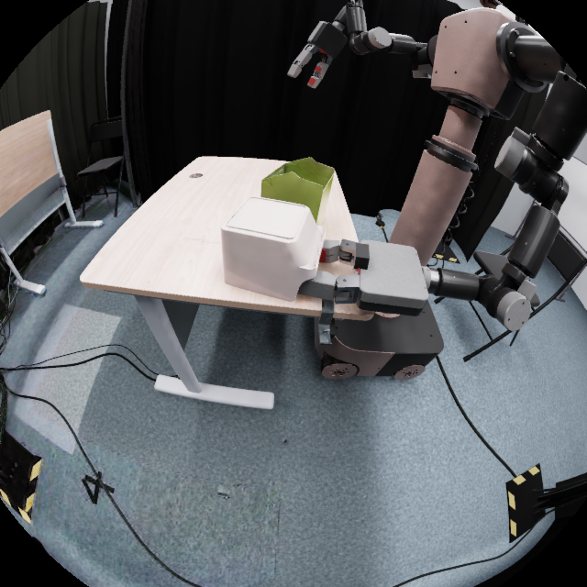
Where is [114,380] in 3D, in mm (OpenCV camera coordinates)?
(-754, 364, 801)

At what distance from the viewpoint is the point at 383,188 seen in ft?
6.07

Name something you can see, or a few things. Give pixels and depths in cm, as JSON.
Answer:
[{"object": "white container", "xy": [276, 240], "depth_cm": 33.3}]

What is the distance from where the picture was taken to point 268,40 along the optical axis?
1.01 m

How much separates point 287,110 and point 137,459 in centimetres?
213.3

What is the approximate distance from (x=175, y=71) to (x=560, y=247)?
268.8 centimetres

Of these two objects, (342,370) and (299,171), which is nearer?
(299,171)

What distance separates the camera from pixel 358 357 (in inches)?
32.05

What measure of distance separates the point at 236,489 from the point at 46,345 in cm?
117.1

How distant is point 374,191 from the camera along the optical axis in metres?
1.84

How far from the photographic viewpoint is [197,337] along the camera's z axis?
1.02 m

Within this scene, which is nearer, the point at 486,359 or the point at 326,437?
the point at 326,437

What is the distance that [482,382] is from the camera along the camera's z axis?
1.00m

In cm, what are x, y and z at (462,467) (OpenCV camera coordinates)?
(72.9, 74.8, 69.5)

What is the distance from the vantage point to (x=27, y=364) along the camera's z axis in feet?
2.28

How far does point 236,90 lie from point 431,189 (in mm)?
1592

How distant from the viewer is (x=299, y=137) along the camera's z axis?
1.53 m

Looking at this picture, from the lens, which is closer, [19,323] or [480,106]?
[480,106]
